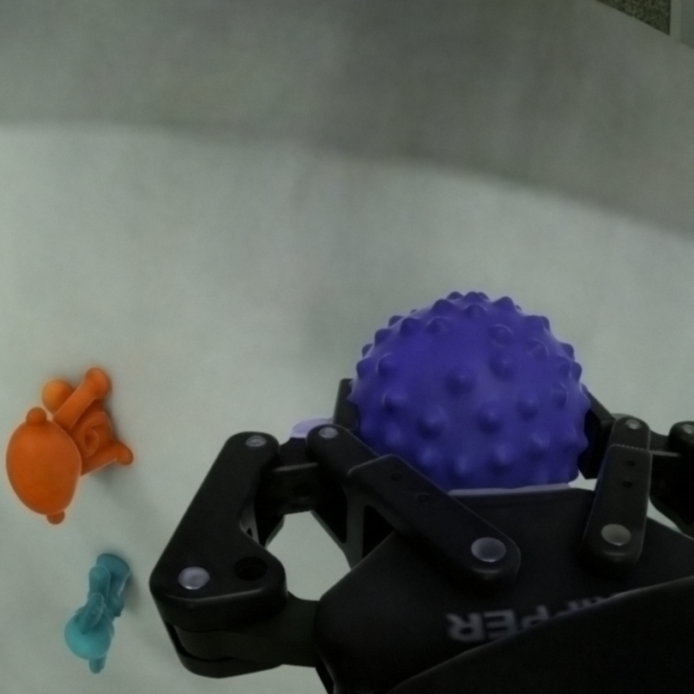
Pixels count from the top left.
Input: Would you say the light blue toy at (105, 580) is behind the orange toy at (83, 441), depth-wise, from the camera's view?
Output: yes
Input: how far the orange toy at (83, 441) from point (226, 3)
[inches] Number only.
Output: 9.5
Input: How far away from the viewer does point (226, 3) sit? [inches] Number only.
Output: 6.7
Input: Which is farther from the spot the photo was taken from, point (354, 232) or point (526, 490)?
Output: point (354, 232)
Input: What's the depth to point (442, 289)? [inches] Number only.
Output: 8.5
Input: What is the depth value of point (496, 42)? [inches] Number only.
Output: 6.8
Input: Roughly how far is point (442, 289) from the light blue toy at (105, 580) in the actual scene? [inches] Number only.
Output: 11.4
